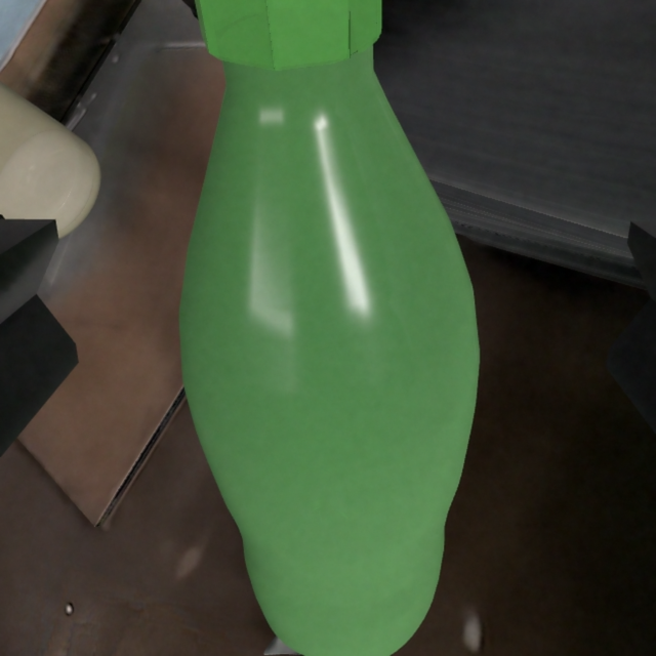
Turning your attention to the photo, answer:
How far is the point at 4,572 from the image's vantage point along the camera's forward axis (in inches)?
15.67

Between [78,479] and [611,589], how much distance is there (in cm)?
27.6

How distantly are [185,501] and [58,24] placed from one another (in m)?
0.33

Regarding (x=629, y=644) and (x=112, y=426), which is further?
(x=112, y=426)

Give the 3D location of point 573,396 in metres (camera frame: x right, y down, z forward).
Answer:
(0.101, 0.028, 0.287)

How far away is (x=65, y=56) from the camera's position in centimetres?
47.6

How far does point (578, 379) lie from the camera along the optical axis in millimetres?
288

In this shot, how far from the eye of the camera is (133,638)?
347 millimetres

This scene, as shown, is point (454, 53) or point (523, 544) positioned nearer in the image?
point (454, 53)

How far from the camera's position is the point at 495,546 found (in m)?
0.28

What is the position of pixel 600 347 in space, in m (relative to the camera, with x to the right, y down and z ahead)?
(0.112, 0.008, 0.288)

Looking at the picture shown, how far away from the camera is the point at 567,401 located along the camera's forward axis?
287mm

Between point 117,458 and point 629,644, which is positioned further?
point 117,458

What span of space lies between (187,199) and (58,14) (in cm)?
17.9

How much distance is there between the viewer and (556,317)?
0.30 meters

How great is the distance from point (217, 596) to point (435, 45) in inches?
10.85

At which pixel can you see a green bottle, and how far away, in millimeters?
(296, 347), 131 millimeters

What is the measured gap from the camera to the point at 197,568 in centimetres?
34.3
